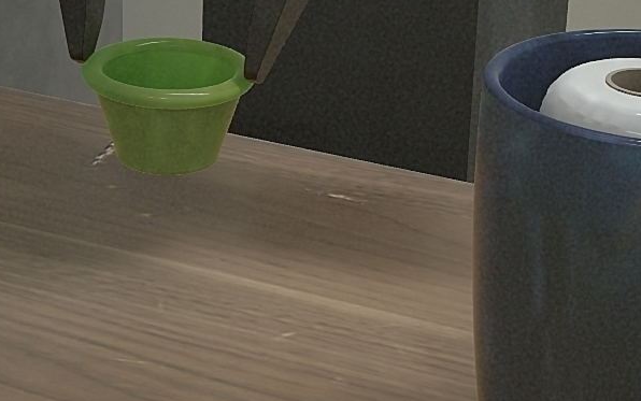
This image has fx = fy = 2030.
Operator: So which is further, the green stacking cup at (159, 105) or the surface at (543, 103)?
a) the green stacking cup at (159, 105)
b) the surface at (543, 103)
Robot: a)
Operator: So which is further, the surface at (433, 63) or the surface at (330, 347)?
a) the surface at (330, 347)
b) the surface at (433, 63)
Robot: b)
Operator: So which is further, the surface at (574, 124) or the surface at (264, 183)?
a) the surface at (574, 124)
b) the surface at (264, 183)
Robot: b)
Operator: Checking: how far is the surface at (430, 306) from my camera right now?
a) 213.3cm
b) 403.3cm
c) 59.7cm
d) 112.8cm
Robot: c)
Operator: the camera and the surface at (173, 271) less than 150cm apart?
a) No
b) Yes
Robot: b)
